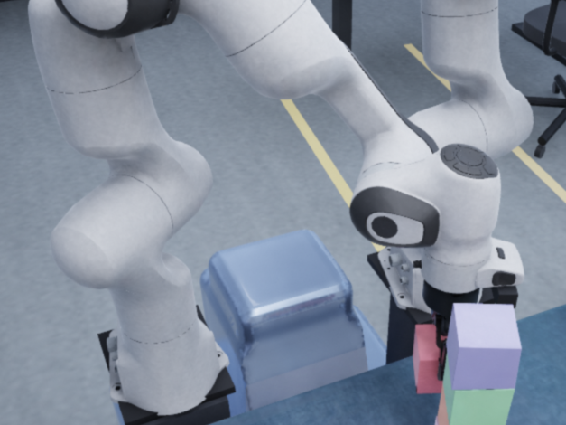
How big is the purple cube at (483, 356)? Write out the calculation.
Actual size ≈ 9.7 cm
Endpoints: (483, 303), (483, 388)
Size in the image = 388 − 303 = 85 px
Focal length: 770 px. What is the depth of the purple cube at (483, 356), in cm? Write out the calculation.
Depth = focal length × actual size ÷ size in the image = 770 × 9.7 ÷ 85 = 87.9 cm
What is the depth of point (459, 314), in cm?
87.7
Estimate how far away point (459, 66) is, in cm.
108.2
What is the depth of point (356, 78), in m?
0.922
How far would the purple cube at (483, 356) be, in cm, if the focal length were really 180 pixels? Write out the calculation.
Depth = focal length × actual size ÷ size in the image = 180 × 9.7 ÷ 85 = 20.5 cm
